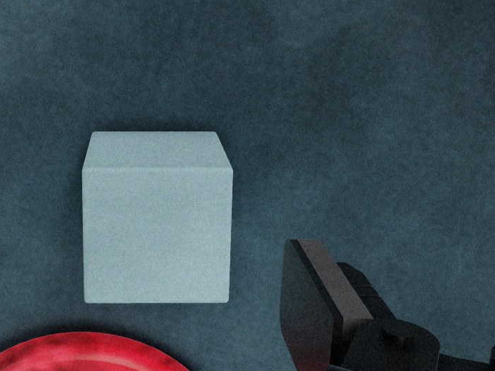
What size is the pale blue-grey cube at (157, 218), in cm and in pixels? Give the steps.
Real size ≈ 4.8 cm
Edge pixels: (157, 131), (157, 302)
Size in pixels = 302 - 131 = 171 px
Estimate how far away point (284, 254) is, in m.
0.15
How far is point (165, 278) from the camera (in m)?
0.17
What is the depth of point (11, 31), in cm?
19.4
